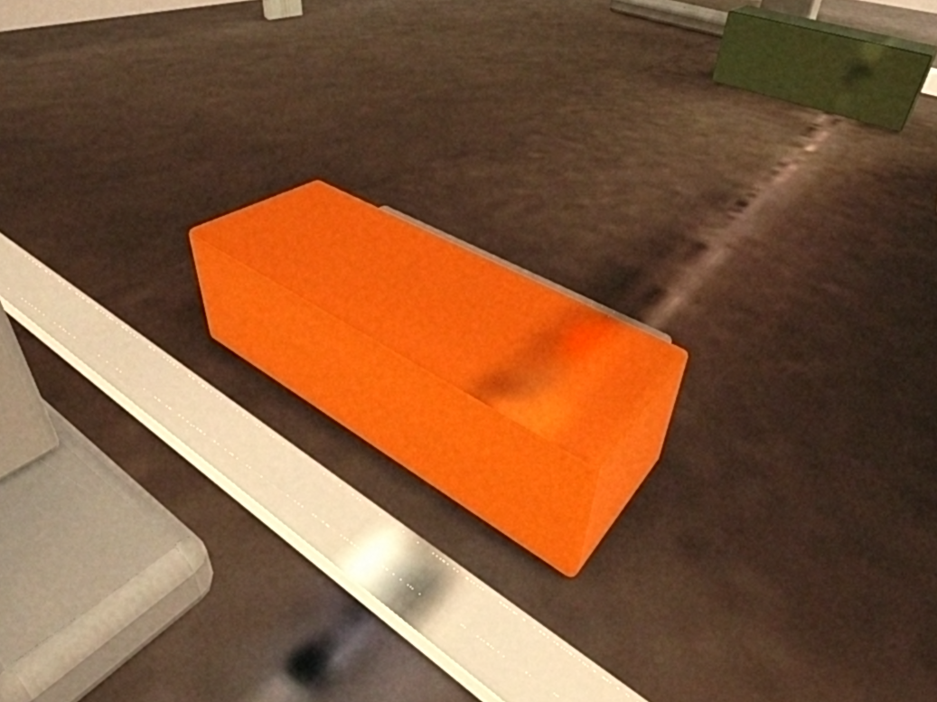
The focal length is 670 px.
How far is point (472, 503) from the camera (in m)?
0.292
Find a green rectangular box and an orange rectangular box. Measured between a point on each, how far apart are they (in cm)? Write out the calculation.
Green rectangular box: at (801, 44), depth: about 81.4 cm
Orange rectangular box: at (305, 284), depth: about 30.8 cm
Offset in the image plane: about 50.9 cm
Depth offset = 81.4 - 30.8 = 50.6 cm
Distance = sqrt(offset in the image plane^2 + depth offset^2) = sqrt(50.9^2 + 50.6^2) = 71.8 cm
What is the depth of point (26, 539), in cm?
23.5
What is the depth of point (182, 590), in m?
0.238
